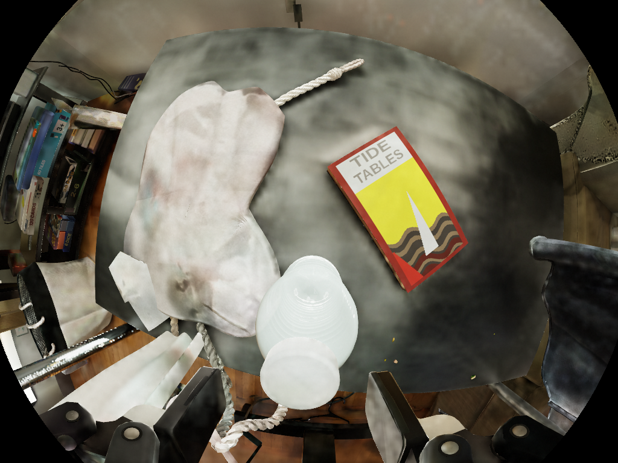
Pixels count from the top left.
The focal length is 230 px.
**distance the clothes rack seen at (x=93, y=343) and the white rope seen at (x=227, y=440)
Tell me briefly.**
Straight line: 25.7 cm.

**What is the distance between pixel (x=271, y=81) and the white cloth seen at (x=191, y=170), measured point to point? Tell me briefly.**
About 17.6 cm, straight-line.

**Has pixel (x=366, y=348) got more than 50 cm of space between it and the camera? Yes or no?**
No.

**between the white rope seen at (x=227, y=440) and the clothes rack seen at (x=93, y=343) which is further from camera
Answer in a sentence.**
The clothes rack is further away.

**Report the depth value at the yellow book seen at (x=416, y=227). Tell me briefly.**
24.7 cm from the camera.

